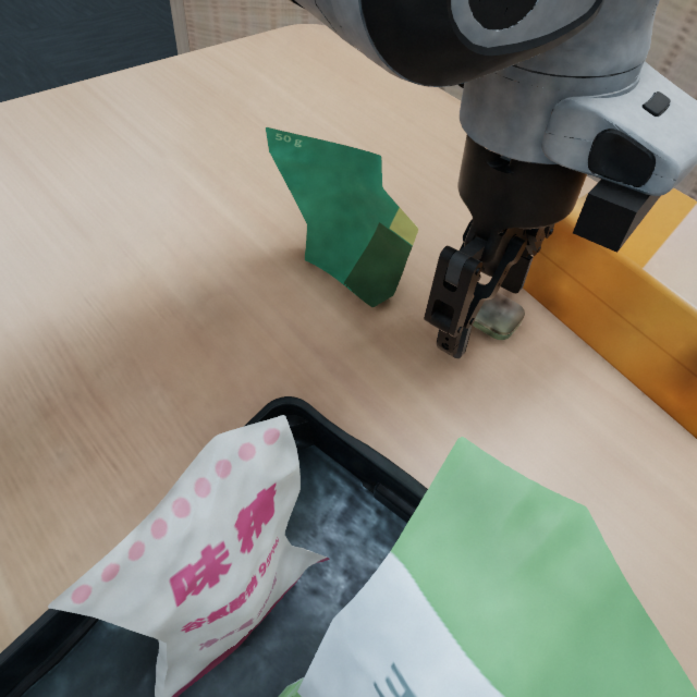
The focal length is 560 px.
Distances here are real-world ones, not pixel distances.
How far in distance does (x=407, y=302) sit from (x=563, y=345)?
0.429 feet

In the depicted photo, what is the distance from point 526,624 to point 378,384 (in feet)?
0.82

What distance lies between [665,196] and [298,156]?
12.24 inches

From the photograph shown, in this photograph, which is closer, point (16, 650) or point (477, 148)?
point (16, 650)

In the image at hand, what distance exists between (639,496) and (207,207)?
0.43m

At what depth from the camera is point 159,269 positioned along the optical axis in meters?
0.47

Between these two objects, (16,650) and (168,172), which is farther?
(168,172)

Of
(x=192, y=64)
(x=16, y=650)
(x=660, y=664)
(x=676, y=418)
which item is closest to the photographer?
(x=660, y=664)

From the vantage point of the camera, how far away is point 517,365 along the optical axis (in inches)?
17.18

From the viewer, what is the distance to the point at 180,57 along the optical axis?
2.323 ft

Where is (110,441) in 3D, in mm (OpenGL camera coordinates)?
(-159, -62, -372)

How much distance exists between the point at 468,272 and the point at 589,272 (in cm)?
16.0

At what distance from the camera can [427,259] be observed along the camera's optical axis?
0.51 m

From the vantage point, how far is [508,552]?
0.19 metres

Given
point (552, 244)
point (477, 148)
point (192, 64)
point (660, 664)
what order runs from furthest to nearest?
point (192, 64)
point (552, 244)
point (477, 148)
point (660, 664)

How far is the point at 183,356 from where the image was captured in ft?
1.38

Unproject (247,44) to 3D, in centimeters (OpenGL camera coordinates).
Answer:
(-13.4, 40.5, -74.3)

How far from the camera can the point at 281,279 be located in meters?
0.48

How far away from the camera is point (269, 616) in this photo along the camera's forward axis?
12.16 inches

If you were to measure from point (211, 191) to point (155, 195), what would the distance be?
5.3cm

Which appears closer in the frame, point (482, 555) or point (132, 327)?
point (482, 555)

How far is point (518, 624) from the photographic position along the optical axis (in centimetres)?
17.5

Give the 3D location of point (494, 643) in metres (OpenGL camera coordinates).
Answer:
(0.046, -0.092, -0.174)
